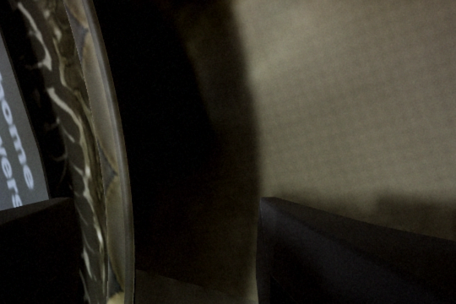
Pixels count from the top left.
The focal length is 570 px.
The gripper must shift which way to line up with pixel (220, 83), left or right? Format: JSON
Answer: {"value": "right"}
In the image from the wrist camera, what shift lines the gripper up on pixel (222, 44) in centimetres? Format: JSON Positive means right and down.
Answer: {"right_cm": 1.2, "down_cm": -1.9}
In the wrist-mounted camera's picture, how far above or below the tool's aim does pixel (220, 83) appear in centimetres? Format: JSON Count down as positive.
Answer: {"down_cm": -1.0}
Looking at this photo, what's the depth of pixel (222, 44) in centimetres? Format: JSON
Answer: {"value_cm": 13.9}
Please report the left/right offset of pixel (54, 138) from the gripper. Use centimetres. Format: JSON Use signs: + is right.
Answer: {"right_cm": -3.4}
